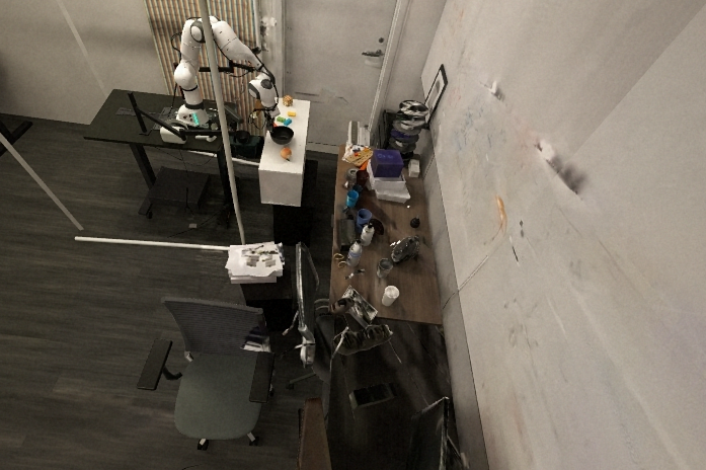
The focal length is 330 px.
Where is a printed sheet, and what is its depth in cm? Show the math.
Pixel: (261, 258)
Edge pixels: (226, 263), (279, 257)
Apparent size = sqrt((279 - 226)**2 + (263 - 257)**2) = 53 px
Actual size ~ 31.4 cm
Depth = focal length * actual size / apparent size = 330 * 31.4 / 53 = 195.5 cm
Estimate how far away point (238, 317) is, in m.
1.514
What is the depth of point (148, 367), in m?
1.479
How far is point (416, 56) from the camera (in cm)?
278.2
